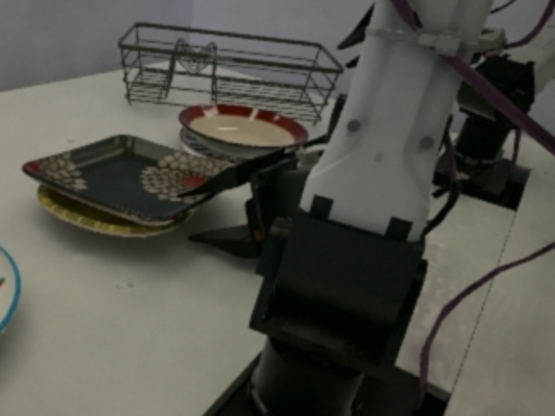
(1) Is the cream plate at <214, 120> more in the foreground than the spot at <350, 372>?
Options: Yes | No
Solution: No
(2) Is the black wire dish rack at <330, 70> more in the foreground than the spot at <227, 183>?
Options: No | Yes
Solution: No
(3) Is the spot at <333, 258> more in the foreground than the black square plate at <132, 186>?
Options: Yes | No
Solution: Yes
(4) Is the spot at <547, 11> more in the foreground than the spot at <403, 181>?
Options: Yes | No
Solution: No
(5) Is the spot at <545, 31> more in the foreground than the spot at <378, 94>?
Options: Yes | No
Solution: No
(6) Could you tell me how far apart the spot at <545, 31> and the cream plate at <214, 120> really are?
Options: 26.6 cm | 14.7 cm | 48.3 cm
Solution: 48.3 cm
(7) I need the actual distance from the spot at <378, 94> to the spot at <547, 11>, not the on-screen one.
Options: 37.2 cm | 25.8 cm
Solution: 37.2 cm
